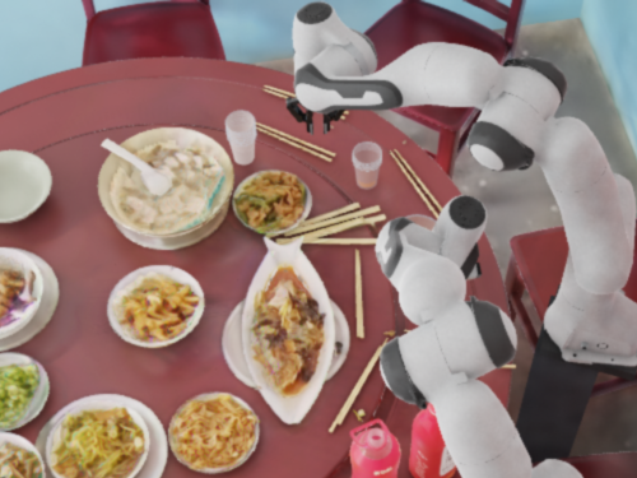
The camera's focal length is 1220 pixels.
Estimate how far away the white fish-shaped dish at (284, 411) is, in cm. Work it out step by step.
True size: about 19.5 cm
Opposite edges: (242, 329), (335, 329)
Apparent size = 335 - 242 = 93 px
Distance from the camera = focal length * true size / apparent size = 1220 * 19.5 / 93 = 255.8 cm
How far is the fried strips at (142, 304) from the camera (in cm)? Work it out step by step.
True size: about 17.0 cm
Opposite edges: (117, 294), (191, 323)
Apparent size = sqrt((191 - 117)^2 + (323 - 294)^2) = 79 px
Distance from the camera = focal length * true size / apparent size = 1220 * 17.0 / 79 = 262.5 cm
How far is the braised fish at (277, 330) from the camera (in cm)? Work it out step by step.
True size: about 15.8 cm
Opposite edges: (249, 330), (324, 330)
Apparent size = 324 - 249 = 75 px
Distance from the camera = focal length * true size / apparent size = 1220 * 15.8 / 75 = 257.0 cm
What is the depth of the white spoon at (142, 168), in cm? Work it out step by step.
True size: about 15.9 cm
Opposite edges: (117, 144), (166, 191)
Apparent size = sqrt((166 - 117)^2 + (191 - 144)^2) = 68 px
Distance from the camera = focal length * true size / apparent size = 1220 * 15.9 / 68 = 285.3 cm
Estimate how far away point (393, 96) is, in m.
2.18
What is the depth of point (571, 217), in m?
2.21
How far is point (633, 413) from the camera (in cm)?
333.6
